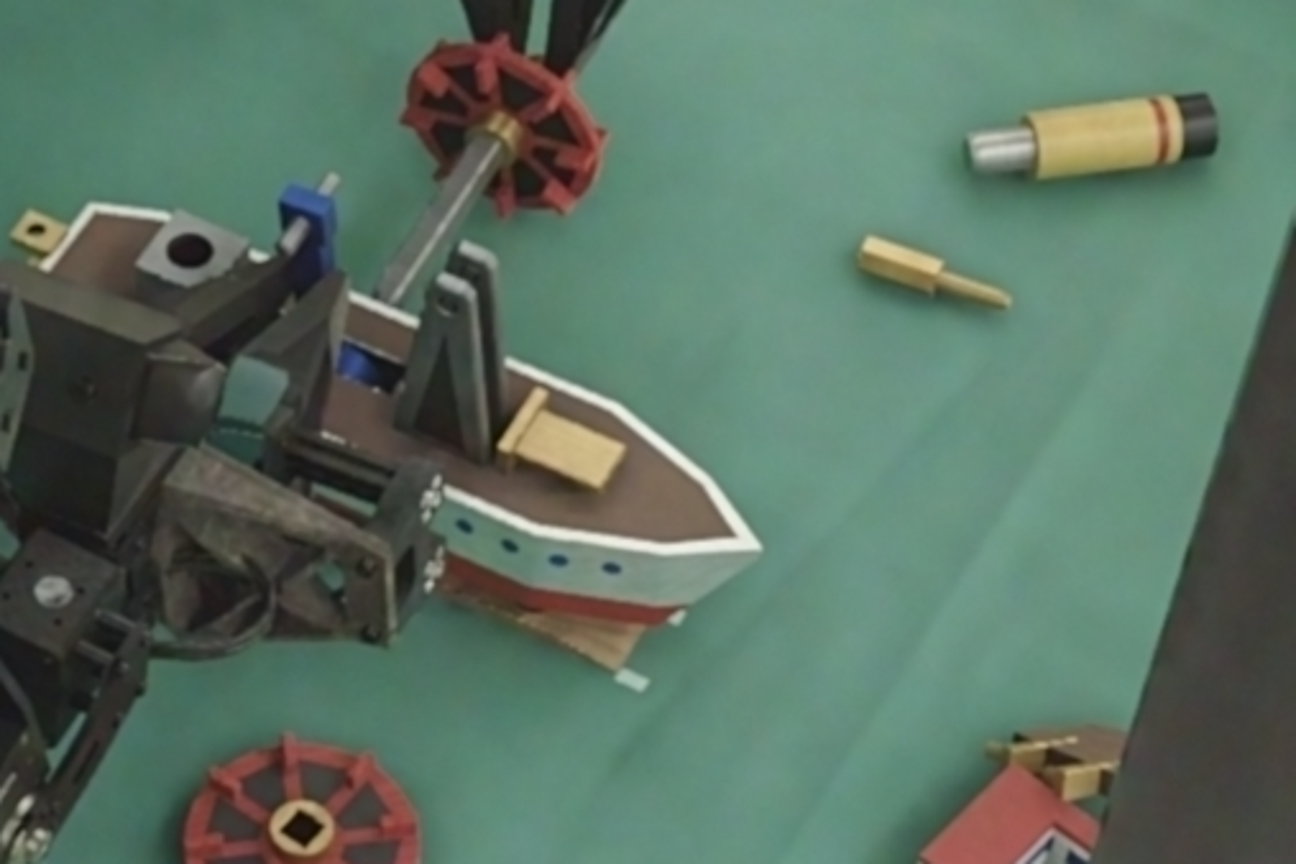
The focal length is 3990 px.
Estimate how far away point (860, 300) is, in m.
1.296
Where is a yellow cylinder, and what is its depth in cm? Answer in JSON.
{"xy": [985, 152], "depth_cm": 131.5}
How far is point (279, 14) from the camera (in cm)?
137.2
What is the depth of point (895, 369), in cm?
127.8
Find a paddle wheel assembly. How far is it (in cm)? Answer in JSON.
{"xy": [512, 126], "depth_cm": 127.4}
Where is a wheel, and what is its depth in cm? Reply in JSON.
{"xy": [379, 839], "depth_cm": 115.1}
